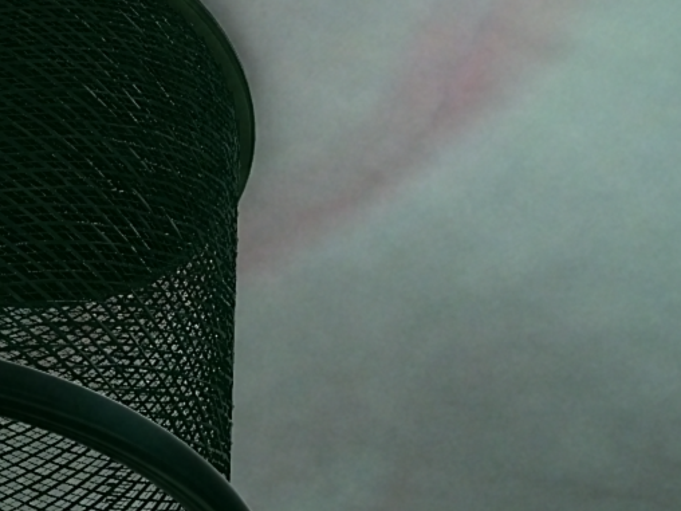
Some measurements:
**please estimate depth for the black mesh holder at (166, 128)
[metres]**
about 0.181 m

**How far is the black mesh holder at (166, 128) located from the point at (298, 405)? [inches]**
about 4.4 in

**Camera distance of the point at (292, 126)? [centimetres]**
about 22.6 cm

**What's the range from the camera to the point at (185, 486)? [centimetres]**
about 13.6 cm

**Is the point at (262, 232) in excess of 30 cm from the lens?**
no

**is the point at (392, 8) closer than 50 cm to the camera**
yes

